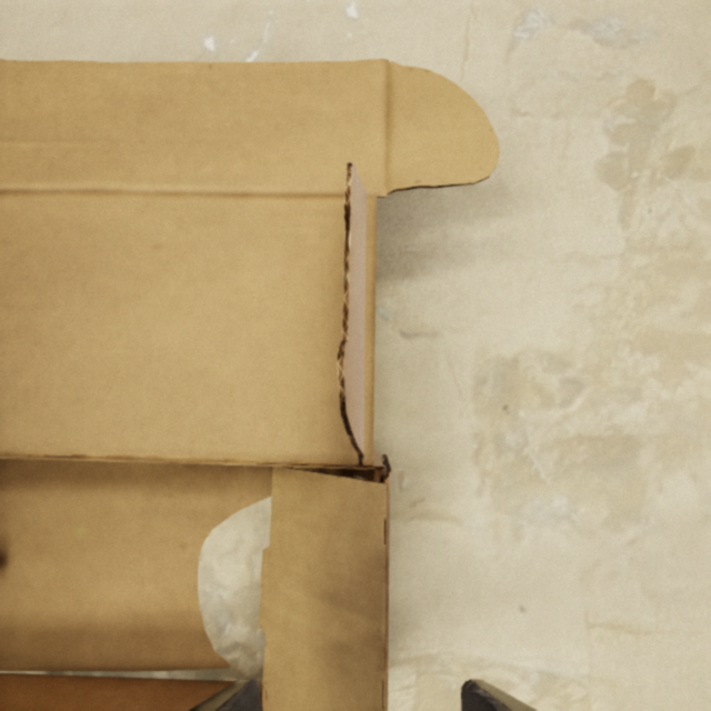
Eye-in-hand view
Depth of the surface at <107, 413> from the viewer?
It's about 14 cm away.
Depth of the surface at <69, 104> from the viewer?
It's about 15 cm away.
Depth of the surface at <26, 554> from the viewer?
It's about 18 cm away.
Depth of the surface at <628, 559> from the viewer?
It's about 18 cm away.
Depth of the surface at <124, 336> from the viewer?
It's about 14 cm away.
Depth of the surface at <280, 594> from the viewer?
It's about 15 cm away.
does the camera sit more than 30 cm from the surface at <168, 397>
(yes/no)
no
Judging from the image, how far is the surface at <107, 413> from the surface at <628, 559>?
21 cm
